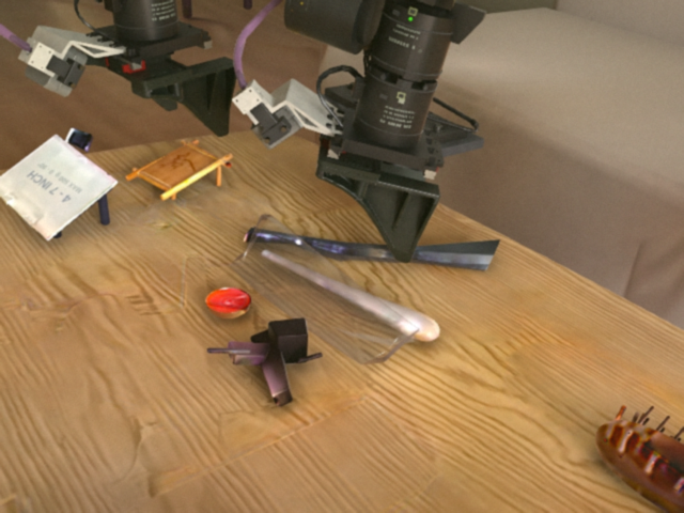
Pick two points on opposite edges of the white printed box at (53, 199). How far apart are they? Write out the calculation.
Real size: about 7.9 cm
Edges: (25, 222), (98, 166)
Size in pixels = sqrt((98 - 25)^2 + (222 - 166)^2) = 92 px
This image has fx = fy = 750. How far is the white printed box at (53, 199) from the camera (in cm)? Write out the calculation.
Distance from the camera = focal length * real size / size in pixels = 750 * 7.9 / 92 = 64.4 cm
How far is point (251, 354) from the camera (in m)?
0.506
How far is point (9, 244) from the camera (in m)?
0.647
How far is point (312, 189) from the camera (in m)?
0.777
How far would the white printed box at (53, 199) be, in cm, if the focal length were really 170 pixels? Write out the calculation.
Distance from the camera = focal length * real size / size in pixels = 170 * 7.9 / 92 = 14.6 cm
